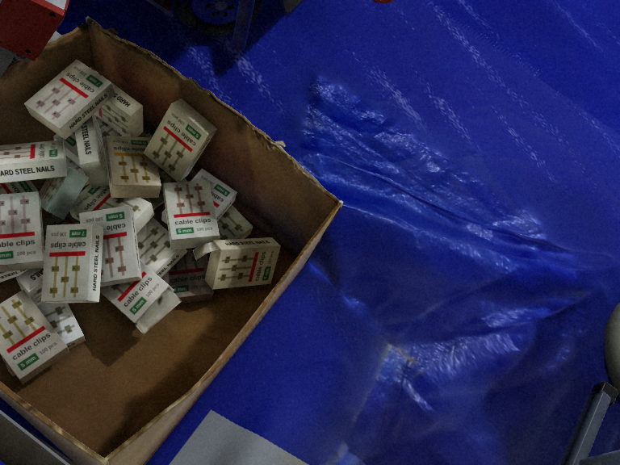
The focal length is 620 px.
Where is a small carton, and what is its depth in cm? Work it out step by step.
Location: (152, 307)
Endpoints: (122, 312), (159, 276)
Size in the image = √((159 − 122)² + (312 − 276)²) = 52 px
Physical size ≈ 6.2 cm
Distance from the camera = focal length × physical size ÷ size in the image = 620 × 6.2 ÷ 52 = 73.9 cm
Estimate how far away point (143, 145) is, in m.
0.854
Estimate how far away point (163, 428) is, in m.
0.690
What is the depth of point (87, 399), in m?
0.764
